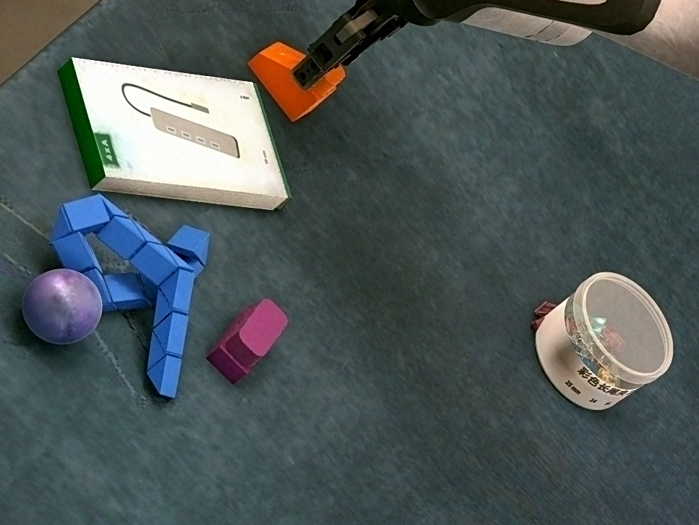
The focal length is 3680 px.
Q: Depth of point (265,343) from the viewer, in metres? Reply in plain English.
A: From the lens, point (265,343) is about 2.92m away.
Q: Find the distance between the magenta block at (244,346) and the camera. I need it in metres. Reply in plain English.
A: Measured from the camera, the magenta block at (244,346) is 2.91m away.
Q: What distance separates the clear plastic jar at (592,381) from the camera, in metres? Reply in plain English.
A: The range from the camera to the clear plastic jar at (592,381) is 3.16m.
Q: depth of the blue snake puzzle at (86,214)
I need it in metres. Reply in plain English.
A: The blue snake puzzle at (86,214) appears at a camera distance of 2.84m.
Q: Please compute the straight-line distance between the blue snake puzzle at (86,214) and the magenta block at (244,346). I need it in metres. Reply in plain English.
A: The estimated distance from the magenta block at (244,346) to the blue snake puzzle at (86,214) is 0.17m.
